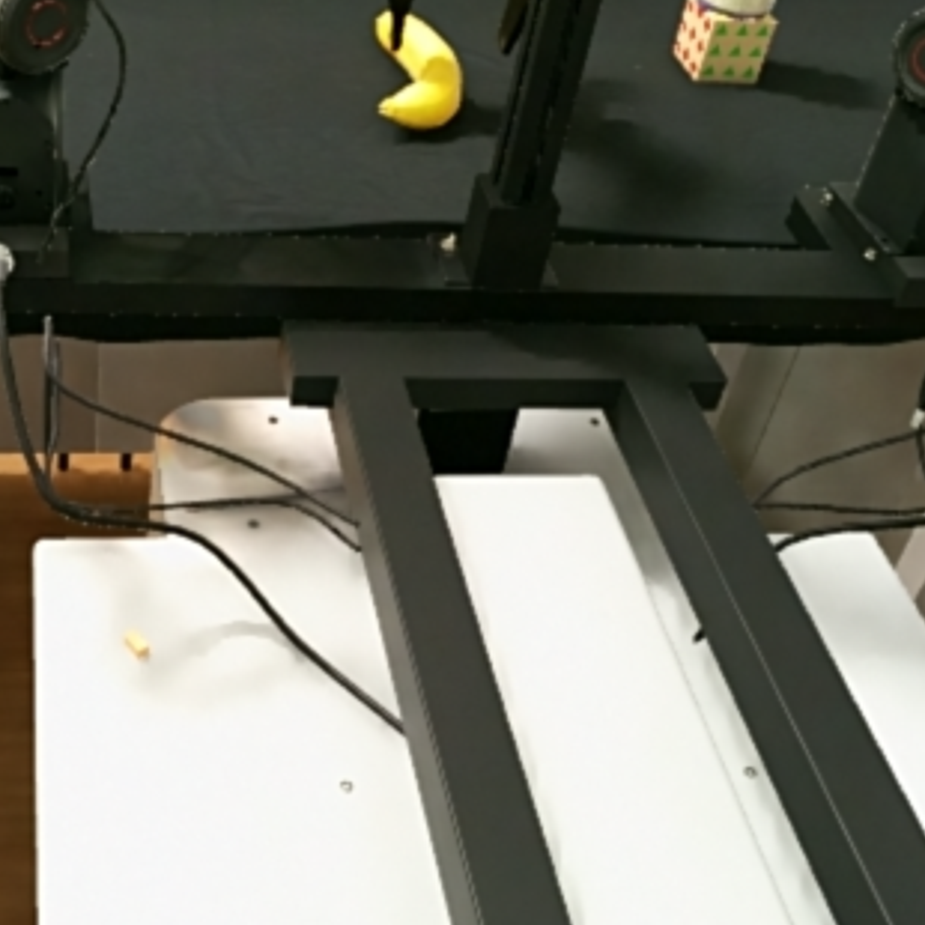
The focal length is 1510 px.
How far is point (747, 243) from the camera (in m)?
1.099
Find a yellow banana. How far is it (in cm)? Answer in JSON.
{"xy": [437, 102], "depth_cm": 115.1}
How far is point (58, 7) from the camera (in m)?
0.829
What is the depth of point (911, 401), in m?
1.570
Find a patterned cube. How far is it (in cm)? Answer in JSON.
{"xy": [714, 40], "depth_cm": 126.9}
